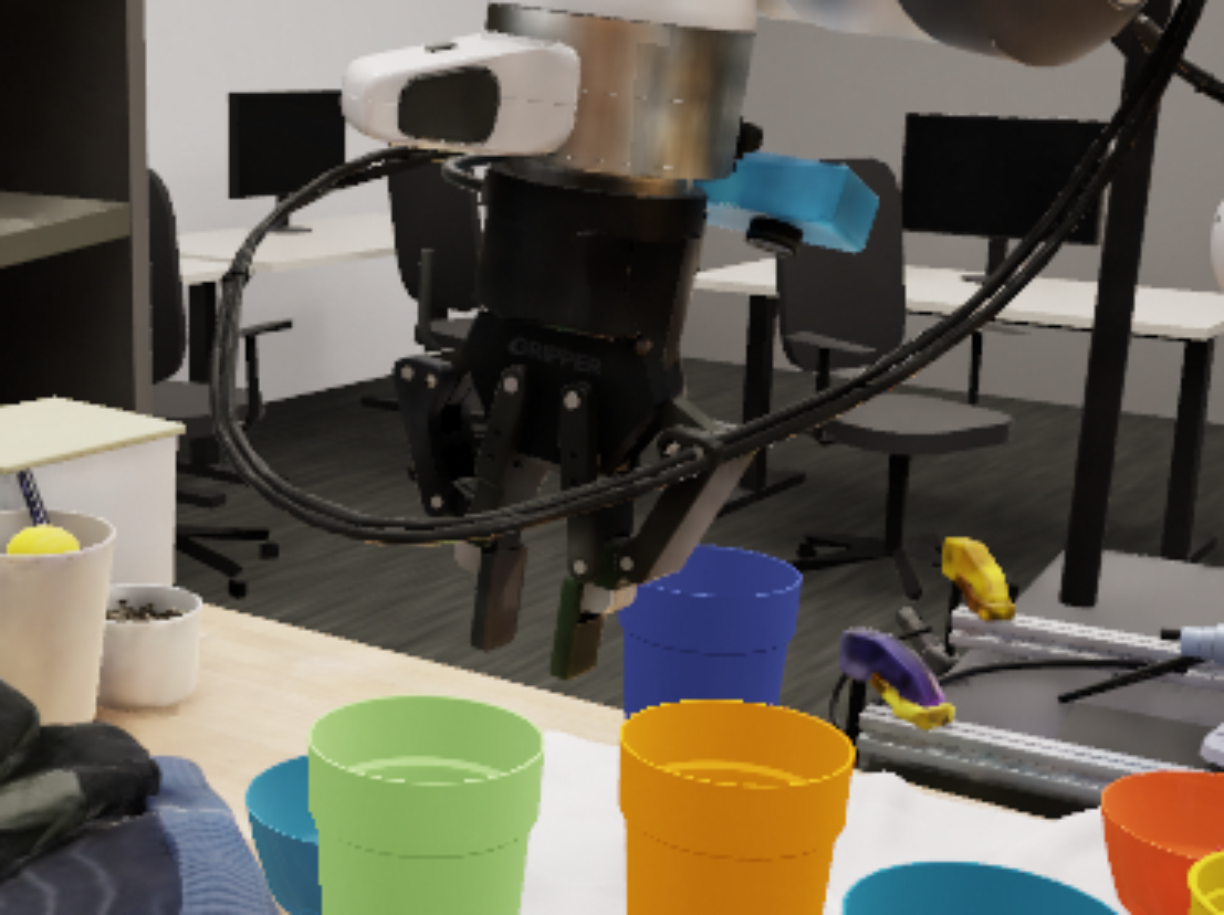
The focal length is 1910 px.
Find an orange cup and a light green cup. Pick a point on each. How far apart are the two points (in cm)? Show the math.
Orange cup: at (724, 823), depth: about 69.0 cm
Light green cup: at (383, 764), depth: about 75.5 cm
Difference in the image plane: about 12.6 cm
Depth difference = 75.5 - 69.0 = 6.5 cm
Straight-line distance = sqrt(difference in the image plane^2 + depth difference^2) = sqrt(12.6^2 + 6.5^2) = 14.2 cm
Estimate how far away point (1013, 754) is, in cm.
122.3
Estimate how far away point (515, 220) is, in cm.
61.9
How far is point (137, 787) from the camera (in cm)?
94.1
